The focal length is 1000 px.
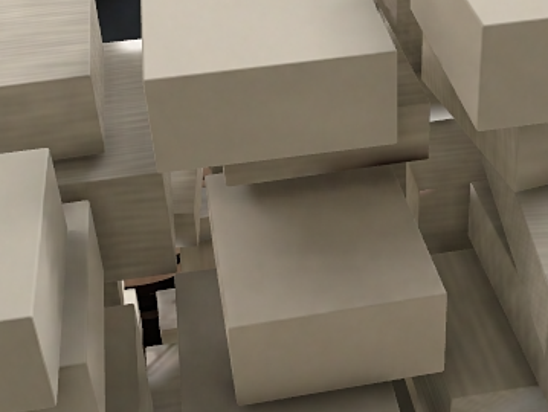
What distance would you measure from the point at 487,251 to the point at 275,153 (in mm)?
132

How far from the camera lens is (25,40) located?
471 mm

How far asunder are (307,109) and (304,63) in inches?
0.80

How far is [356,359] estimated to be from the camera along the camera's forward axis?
400mm

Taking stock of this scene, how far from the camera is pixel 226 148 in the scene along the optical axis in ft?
1.28

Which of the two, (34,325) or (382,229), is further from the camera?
(382,229)

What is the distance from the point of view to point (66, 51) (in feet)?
1.51

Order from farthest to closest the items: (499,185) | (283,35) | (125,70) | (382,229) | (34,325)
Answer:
(125,70)
(499,185)
(382,229)
(283,35)
(34,325)

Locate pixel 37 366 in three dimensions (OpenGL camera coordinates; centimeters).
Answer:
(-7.9, -5.3, -34.2)

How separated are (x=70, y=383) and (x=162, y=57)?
12.6cm

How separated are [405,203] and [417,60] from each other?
10.7cm

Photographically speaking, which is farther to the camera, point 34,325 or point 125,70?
point 125,70

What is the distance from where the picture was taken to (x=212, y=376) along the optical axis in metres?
0.42

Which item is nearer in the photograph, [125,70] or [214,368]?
[214,368]

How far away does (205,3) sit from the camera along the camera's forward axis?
0.41m

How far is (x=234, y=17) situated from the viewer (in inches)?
15.83

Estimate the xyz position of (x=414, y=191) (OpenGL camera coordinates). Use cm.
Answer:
(7.0, 0.7, -49.9)

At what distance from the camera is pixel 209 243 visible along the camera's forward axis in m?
0.64

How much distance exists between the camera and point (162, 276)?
0.72 metres

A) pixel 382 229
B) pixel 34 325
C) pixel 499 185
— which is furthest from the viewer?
pixel 499 185

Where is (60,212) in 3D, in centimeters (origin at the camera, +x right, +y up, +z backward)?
(-8.8, -0.3, -41.7)

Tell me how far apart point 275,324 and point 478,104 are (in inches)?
4.42

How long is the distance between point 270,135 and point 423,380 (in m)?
0.16
